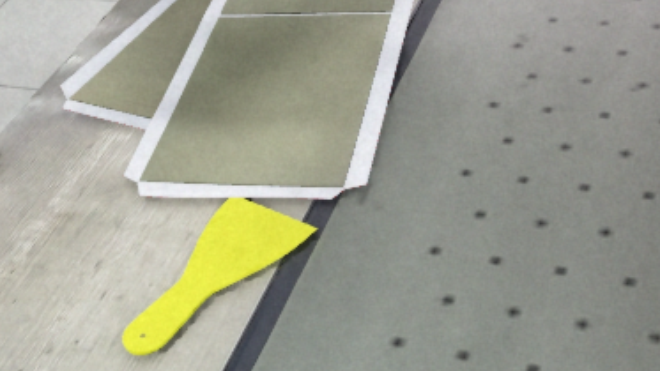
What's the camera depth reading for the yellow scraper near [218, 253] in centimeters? 72.3 cm
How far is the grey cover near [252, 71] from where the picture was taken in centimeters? 88.9 cm
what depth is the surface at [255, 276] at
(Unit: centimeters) 71.0 cm
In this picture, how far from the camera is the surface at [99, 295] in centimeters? 71.5 cm
